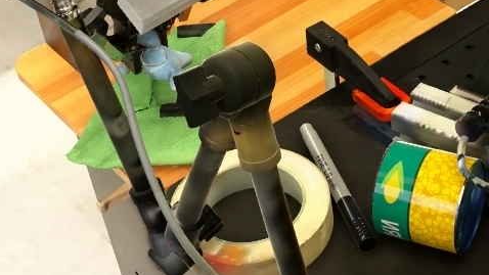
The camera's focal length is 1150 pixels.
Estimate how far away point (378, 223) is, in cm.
76.2
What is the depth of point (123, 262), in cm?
151.3
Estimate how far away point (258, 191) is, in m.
0.628
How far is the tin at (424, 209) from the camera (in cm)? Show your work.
Physical span ~ 6.2 cm
Edges: (416, 242), (440, 150)
Span in the image = sqrt((440 - 416)**2 + (242 - 150)**2) = 95 px
Distance = focal length * physical span / span in the image = 1150 * 6.2 / 95 = 75.1 cm
